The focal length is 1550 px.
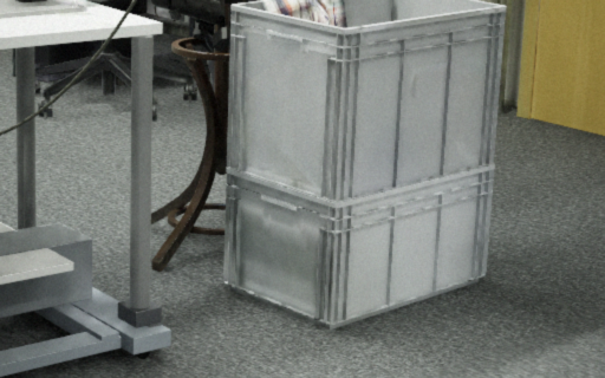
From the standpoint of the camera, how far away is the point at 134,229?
346.0cm

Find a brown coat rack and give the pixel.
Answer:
(195, 191)

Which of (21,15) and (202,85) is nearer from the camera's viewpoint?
(21,15)

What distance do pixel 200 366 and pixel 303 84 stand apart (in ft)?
2.32

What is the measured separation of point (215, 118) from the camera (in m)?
4.18

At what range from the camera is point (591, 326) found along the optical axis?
3828mm

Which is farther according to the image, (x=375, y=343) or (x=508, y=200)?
(x=508, y=200)

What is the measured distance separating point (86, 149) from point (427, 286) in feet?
5.66

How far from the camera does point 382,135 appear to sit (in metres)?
3.70

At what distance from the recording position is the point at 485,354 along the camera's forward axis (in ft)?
11.88

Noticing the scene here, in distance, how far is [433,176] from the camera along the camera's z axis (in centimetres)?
387.2

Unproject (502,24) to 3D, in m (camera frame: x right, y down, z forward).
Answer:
(0.506, -0.417, 3.918)

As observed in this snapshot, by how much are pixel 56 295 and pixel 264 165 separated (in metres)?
0.60

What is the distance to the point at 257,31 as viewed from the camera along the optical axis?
373.6cm

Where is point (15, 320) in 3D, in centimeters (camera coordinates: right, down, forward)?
(-68.6, 31.6, 371.4)

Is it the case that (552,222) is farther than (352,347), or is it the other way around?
(552,222)

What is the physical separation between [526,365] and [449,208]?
54.3 centimetres

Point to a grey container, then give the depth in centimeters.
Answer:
(285, 129), 372.4 centimeters

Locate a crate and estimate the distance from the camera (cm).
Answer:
(345, 260), 371.2 cm

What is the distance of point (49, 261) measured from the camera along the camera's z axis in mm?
3467
